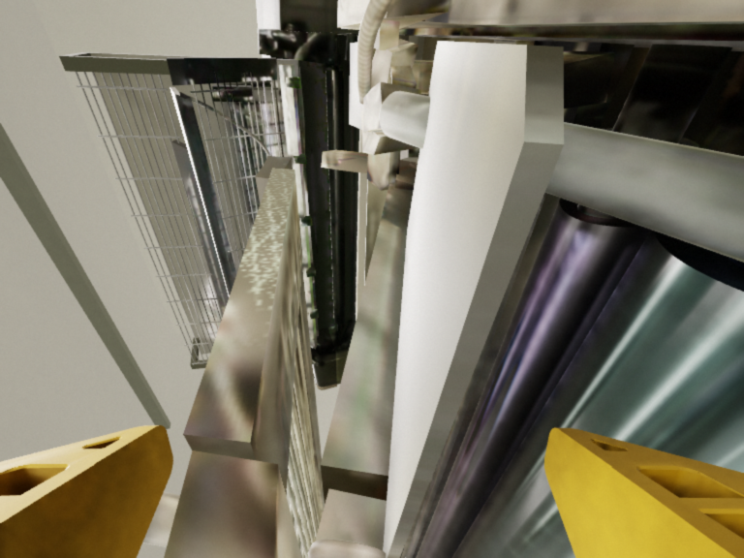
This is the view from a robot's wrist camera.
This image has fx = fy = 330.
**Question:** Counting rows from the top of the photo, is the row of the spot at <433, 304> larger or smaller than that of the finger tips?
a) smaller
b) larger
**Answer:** a)

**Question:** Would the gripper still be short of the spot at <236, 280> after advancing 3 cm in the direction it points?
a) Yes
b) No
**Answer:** a)

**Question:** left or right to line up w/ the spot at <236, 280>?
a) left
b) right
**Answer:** a)

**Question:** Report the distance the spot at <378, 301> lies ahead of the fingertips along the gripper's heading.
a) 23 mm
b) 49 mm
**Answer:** b)

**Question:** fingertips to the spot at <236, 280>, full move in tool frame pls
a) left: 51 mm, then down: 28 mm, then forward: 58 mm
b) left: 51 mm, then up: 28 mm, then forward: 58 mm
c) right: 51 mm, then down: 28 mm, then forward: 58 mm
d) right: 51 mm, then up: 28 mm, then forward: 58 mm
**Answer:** b)

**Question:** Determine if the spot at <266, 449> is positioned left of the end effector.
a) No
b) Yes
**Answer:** b)

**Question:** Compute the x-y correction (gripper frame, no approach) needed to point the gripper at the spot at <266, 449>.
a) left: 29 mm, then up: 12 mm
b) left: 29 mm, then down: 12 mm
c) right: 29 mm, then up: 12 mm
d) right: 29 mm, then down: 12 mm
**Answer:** b)

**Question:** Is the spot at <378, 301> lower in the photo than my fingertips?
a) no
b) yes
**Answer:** a)

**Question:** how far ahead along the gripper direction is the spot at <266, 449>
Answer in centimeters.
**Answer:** 1.3 cm

